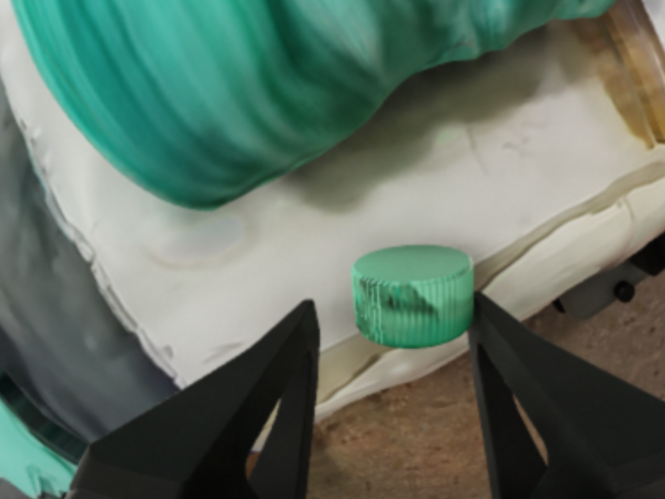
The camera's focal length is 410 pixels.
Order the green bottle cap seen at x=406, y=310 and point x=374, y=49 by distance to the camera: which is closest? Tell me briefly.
Point x=374, y=49, by the look of it.
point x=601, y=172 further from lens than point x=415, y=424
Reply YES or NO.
NO.
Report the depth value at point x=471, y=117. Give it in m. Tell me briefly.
Estimated at 0.106 metres.
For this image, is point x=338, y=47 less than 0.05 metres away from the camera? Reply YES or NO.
NO.
